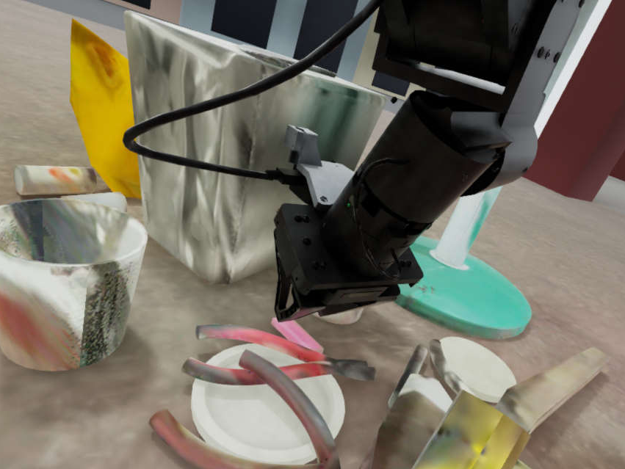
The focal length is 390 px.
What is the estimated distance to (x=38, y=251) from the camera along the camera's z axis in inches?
11.21

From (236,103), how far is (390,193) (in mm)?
143

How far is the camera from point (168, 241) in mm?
413

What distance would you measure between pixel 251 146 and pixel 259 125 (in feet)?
0.056

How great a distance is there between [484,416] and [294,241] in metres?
0.179

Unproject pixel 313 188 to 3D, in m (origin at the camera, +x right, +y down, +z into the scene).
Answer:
(0.002, -0.032, 0.281)

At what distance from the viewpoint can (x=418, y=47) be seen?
0.194 m

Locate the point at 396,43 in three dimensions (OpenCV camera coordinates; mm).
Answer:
(44, -97, 204)

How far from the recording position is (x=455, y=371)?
35.9cm

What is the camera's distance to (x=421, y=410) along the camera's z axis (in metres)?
0.257

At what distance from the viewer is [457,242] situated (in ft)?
1.687

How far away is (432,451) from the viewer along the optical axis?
0.275ft

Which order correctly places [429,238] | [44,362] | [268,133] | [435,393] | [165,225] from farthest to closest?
[429,238]
[165,225]
[268,133]
[435,393]
[44,362]

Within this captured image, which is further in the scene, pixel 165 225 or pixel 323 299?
pixel 165 225

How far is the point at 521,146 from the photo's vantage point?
0.246 metres

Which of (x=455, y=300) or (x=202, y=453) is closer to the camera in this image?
(x=202, y=453)

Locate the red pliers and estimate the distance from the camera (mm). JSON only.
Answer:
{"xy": [352, 370], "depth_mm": 303}

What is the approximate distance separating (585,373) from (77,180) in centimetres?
58.6
